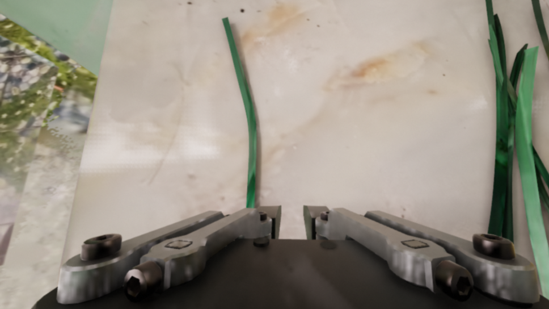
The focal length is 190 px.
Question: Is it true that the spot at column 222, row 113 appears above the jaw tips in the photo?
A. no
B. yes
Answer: B.

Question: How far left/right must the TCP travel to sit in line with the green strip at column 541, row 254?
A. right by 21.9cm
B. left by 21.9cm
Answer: A.

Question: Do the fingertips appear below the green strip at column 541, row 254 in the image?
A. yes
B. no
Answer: B.

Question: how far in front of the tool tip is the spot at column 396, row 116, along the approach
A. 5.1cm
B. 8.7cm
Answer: A.

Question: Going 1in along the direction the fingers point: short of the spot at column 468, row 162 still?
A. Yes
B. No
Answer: A.

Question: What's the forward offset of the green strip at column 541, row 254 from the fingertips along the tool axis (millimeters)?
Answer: 20mm

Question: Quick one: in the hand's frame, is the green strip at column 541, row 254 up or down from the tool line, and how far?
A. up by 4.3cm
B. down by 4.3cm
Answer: B.

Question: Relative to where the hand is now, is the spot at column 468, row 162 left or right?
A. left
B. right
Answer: B.

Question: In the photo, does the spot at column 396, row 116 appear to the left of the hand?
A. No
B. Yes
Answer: A.

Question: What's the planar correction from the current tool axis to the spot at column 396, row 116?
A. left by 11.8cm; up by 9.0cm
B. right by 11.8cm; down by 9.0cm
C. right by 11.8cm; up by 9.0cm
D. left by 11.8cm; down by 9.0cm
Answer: C.

